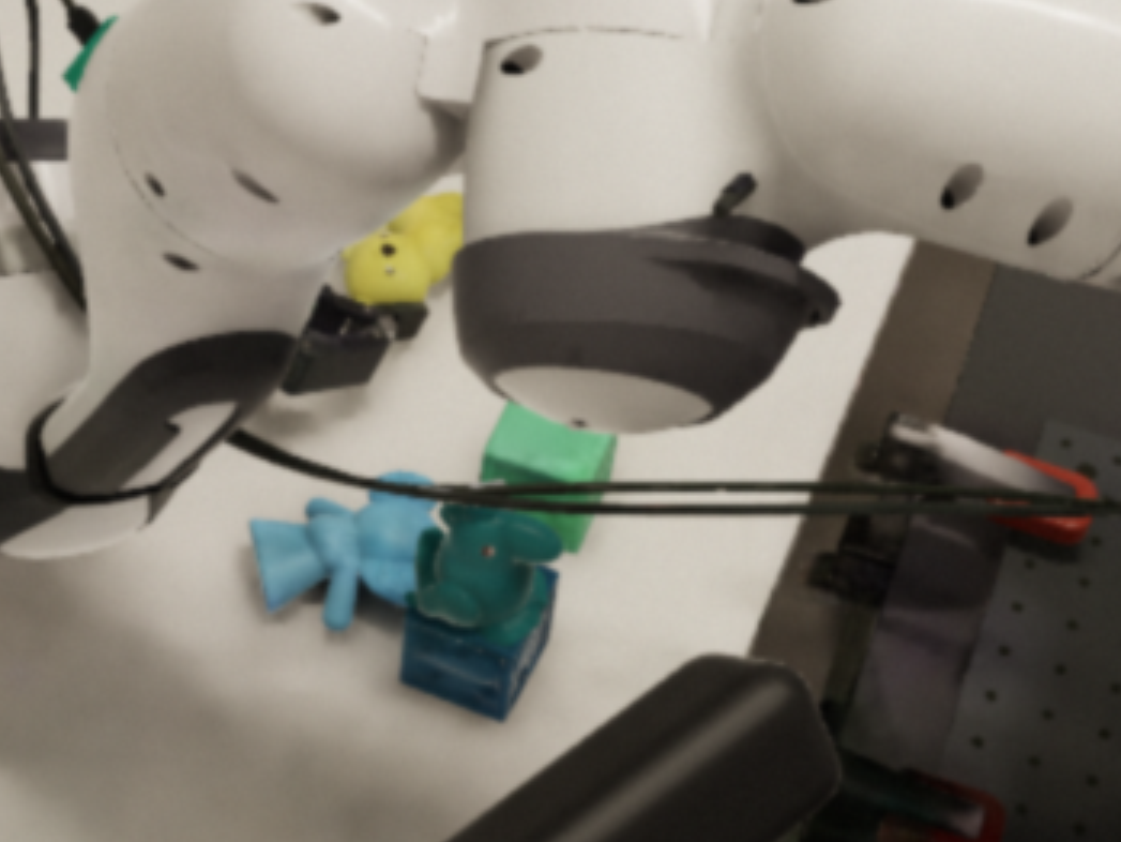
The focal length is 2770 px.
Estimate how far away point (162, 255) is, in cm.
94.6
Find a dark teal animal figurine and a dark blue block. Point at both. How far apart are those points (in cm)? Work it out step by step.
Dark teal animal figurine: pixel (505, 589), depth ≈ 122.5 cm
Dark blue block: pixel (454, 657), depth ≈ 125.5 cm
Difference across the image ≈ 4.2 cm
Depth difference = 125.5 - 122.5 = 3.0 cm
Distance = √(difference across the image² + depth difference²) = √(4.2² + 3.0²) = 5.2 cm
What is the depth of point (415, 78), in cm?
86.2
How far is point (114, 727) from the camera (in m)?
1.25
